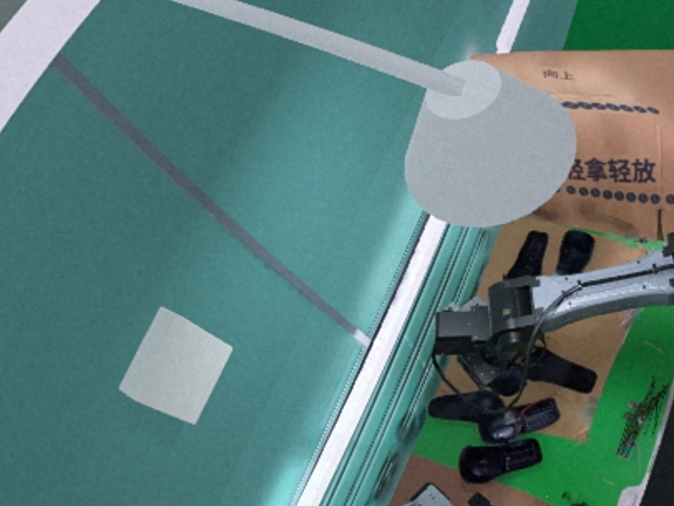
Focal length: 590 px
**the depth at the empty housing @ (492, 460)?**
96.0cm.

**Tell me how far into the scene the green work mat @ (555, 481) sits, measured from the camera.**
89.5cm.

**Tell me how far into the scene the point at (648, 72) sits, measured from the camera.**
71.6cm.

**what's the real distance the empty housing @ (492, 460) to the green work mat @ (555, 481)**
11.8cm.

